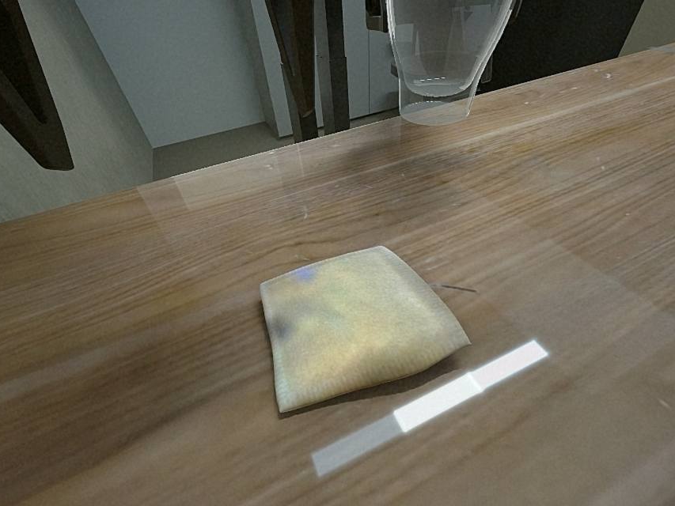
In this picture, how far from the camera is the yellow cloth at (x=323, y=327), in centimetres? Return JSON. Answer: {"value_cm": 17.8}
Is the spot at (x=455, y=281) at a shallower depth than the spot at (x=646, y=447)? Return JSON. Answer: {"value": false}
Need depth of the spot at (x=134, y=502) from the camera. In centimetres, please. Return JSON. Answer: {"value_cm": 13.6}
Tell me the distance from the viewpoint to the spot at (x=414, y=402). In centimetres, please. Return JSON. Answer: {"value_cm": 15.8}
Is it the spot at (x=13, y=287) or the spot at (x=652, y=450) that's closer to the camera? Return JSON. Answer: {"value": "spot at (x=652, y=450)"}
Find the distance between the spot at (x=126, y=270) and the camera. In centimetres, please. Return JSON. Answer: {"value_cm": 24.5}
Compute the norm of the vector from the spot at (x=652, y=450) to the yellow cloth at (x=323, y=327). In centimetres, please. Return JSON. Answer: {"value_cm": 15.6}
